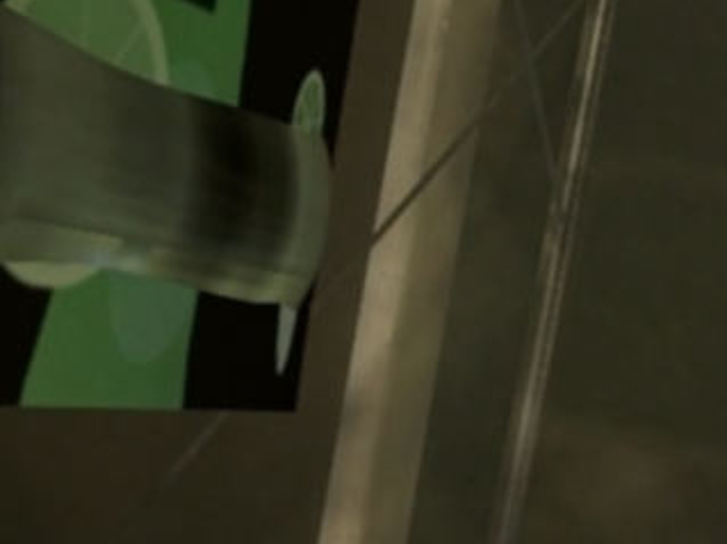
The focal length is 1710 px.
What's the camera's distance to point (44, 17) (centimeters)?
16.1
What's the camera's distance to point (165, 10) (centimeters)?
18.1
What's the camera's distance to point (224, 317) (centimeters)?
20.4
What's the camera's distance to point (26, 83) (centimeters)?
15.6
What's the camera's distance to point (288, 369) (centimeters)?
22.2
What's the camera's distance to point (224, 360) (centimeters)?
20.5
